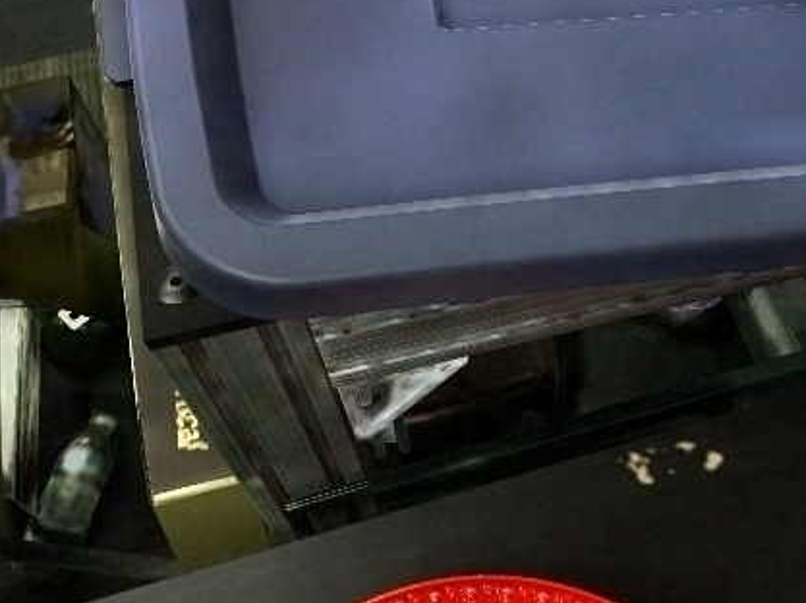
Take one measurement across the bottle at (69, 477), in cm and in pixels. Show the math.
Actual span ≈ 5.7 cm
Opposite edges: (52, 470), (100, 490)
Span in the image = √((100 − 52)² + (490 − 470)²) = 52 px
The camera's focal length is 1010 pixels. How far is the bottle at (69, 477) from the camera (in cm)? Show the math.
Distance from the camera = focal length × actual span ÷ span in the image = 1010 × 5.7 ÷ 52 = 110.7 cm
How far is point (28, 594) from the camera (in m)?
1.134
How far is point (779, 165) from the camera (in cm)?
29.9
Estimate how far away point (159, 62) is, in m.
0.280
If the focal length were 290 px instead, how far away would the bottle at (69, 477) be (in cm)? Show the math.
Distance from the camera = focal length × actual span ÷ span in the image = 290 × 5.7 ÷ 52 = 31.8 cm
